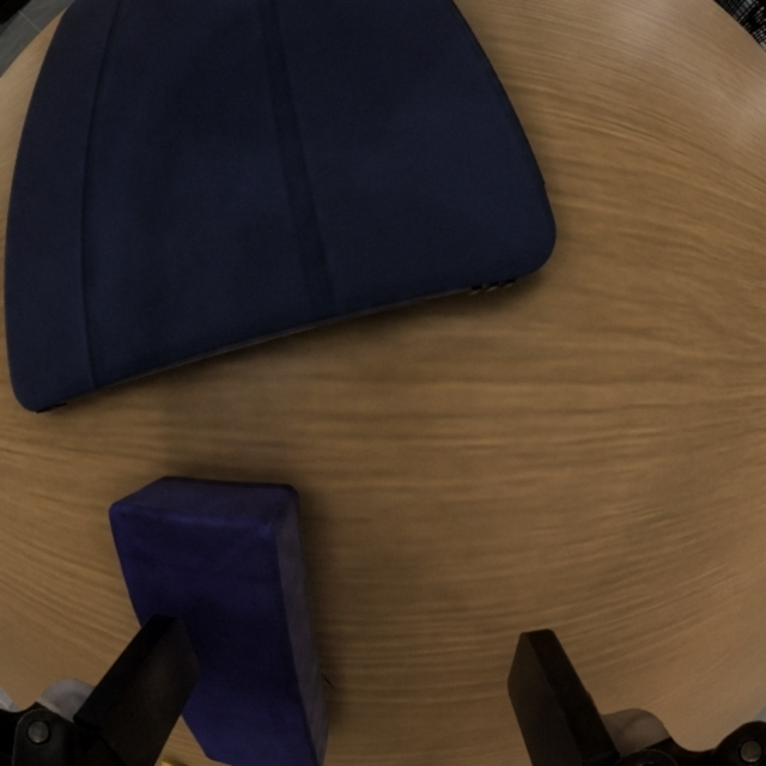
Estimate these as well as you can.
For the tablet case @ (360,144), what's the left/right correction for the gripper?
=> Right: 0.2 centimeters.
How much higher or lower than the tool line is the surface at (468,309), as seen by the wrist camera?
=> Up: 8.0 centimeters.
Please estimate the fingertips' distance from the surface at (312,558).
=> About 3.5 centimeters.
If the hand keeps moving straight where it points, how far until the fingertips are level with the tablet case @ (360,144)?
=> About 2.2 centimeters.
